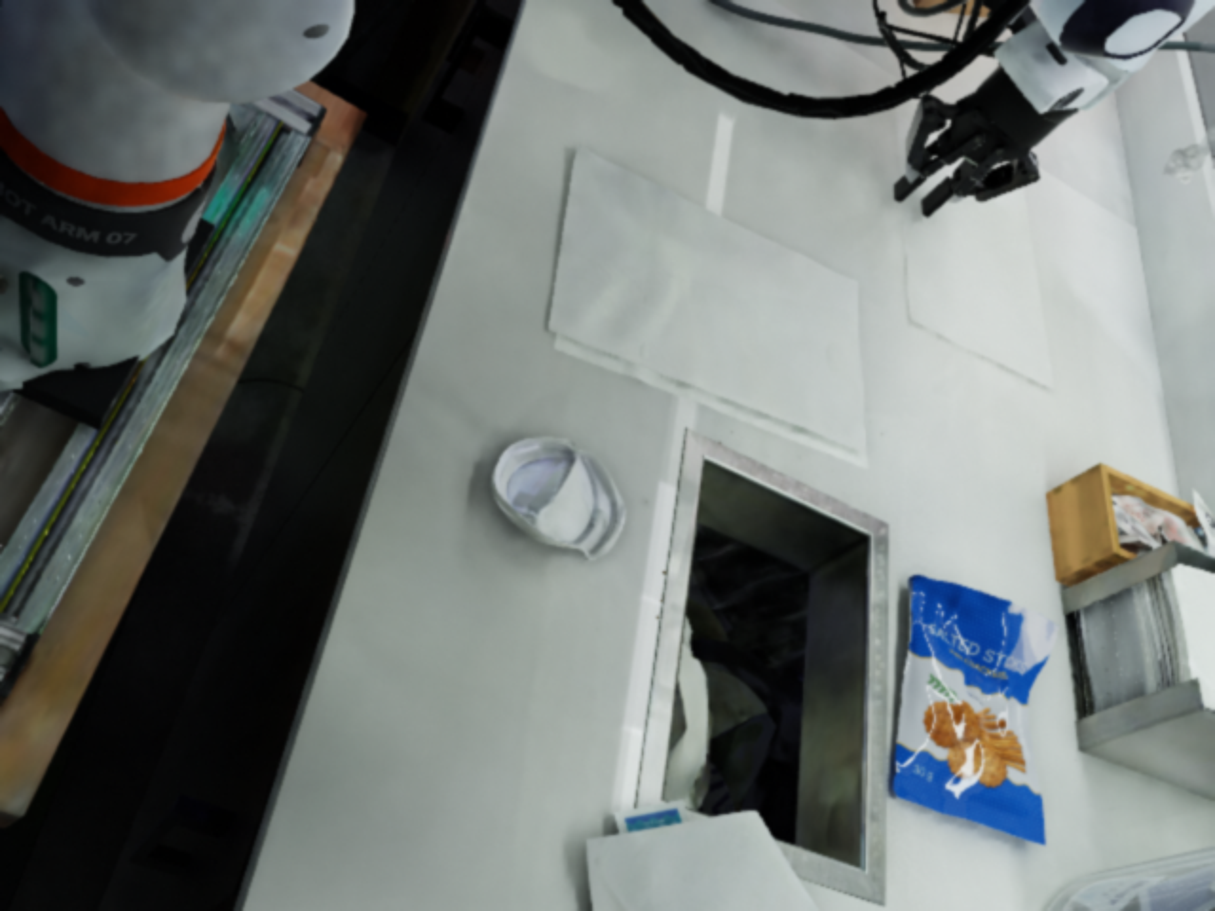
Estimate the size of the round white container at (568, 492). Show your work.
True span ≈ 9.2 cm
Edges: (497, 462), (622, 524)
Span in the image = √((622 − 497)² + (524 − 462)²) = 140 px
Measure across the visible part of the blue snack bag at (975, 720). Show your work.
True span ≈ 16.4 cm
Edges: (969, 819), (983, 592)
Span in the image = √((983 − 969)² + (819 − 592)²) = 227 px
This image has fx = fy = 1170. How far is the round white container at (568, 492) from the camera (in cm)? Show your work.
Depth = focal length × true span / span in the image = 1170 × 9.2 / 140 = 76.9 cm
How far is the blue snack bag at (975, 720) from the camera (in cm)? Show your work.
Depth = focal length × true span / span in the image = 1170 × 16.4 / 227 = 84.5 cm
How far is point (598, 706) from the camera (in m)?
0.705
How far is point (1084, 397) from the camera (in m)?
1.130
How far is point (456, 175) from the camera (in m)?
1.032
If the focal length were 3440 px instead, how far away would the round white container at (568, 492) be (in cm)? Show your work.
Depth = focal length × true span / span in the image = 3440 × 9.2 / 140 = 226.1 cm
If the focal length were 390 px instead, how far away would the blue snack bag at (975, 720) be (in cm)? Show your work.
Depth = focal length × true span / span in the image = 390 × 16.4 / 227 = 28.2 cm
